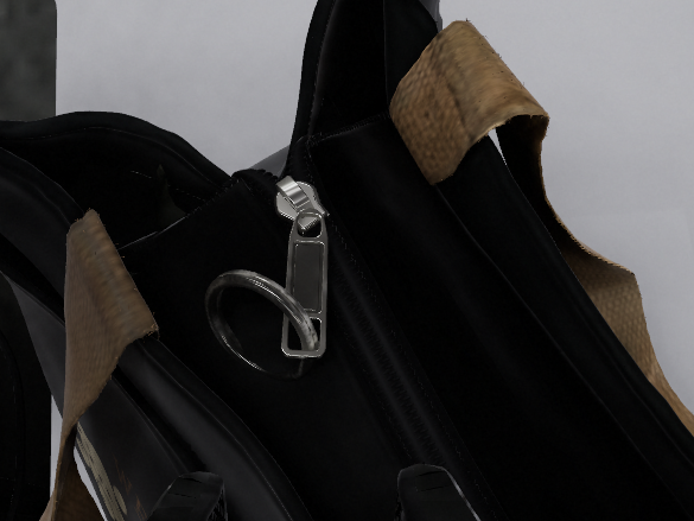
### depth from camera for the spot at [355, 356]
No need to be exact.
17 centimeters

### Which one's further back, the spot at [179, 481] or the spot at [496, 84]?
the spot at [496, 84]

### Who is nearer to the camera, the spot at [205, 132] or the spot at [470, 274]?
the spot at [470, 274]

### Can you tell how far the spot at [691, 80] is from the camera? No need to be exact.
39 centimeters

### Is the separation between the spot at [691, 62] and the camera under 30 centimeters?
no

